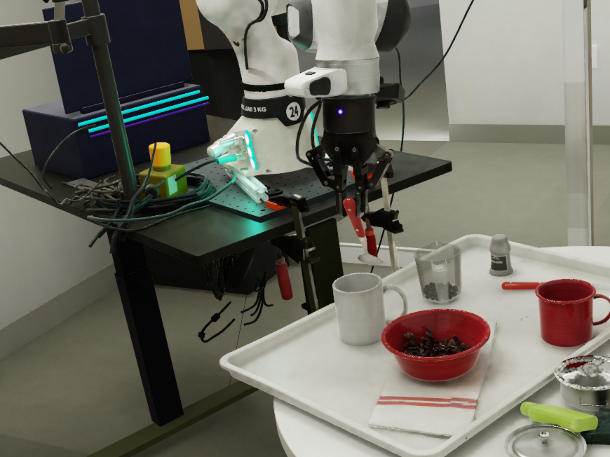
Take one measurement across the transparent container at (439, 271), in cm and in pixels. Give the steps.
True span ≈ 7.6 cm
Opposite edges: (417, 272), (461, 272)
Apparent span = 461 − 417 = 44 px
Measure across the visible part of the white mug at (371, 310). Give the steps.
True span ≈ 11.9 cm
Opposite edges: (367, 272), (376, 343)
Apparent span = √((376 − 367)² + (343 − 272)²) = 72 px
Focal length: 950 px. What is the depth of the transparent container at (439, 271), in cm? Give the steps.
Depth = focal length × true span ÷ apparent span = 950 × 7.6 ÷ 44 = 164.1 cm
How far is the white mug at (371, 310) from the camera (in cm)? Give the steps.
Depth = focal length × true span ÷ apparent span = 950 × 11.9 ÷ 72 = 157.0 cm
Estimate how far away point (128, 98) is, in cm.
211.0
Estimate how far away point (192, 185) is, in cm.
189.5
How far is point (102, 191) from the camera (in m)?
1.82
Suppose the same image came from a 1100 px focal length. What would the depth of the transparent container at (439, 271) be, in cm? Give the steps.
Depth = focal length × true span ÷ apparent span = 1100 × 7.6 ÷ 44 = 190.0 cm
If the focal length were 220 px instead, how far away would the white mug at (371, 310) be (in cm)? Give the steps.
Depth = focal length × true span ÷ apparent span = 220 × 11.9 ÷ 72 = 36.4 cm
